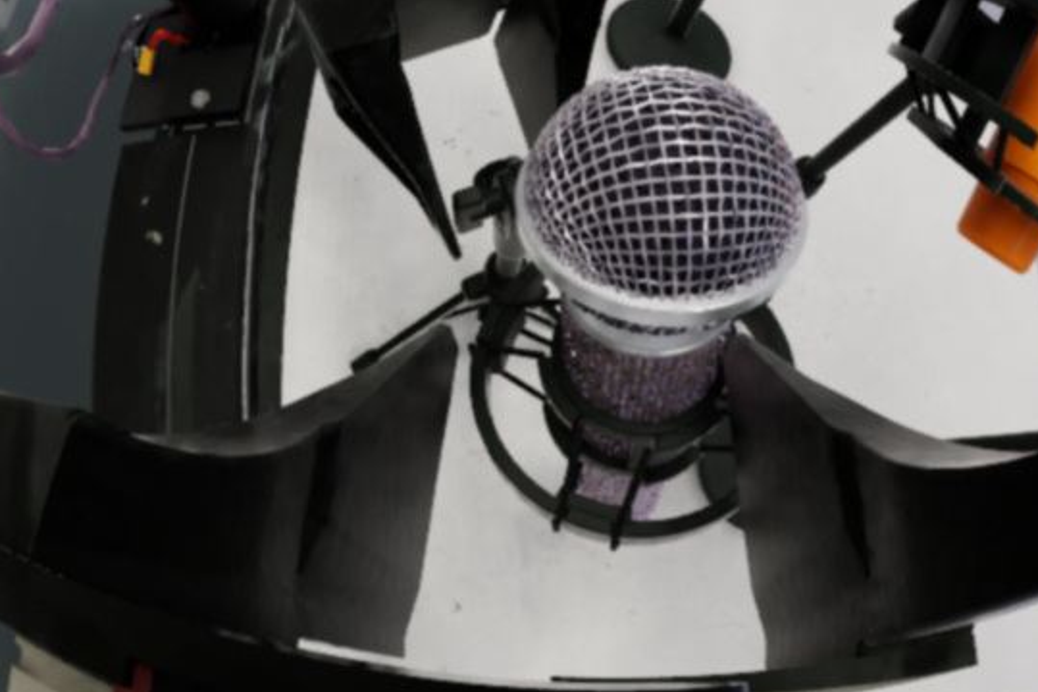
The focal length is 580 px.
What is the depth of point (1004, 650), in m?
0.405
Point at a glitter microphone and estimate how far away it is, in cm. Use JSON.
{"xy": [659, 272], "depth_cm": 8.9}
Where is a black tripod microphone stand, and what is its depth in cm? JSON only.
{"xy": [513, 295], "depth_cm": 17.6}
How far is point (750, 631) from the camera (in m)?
0.366
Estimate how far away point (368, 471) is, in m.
0.090
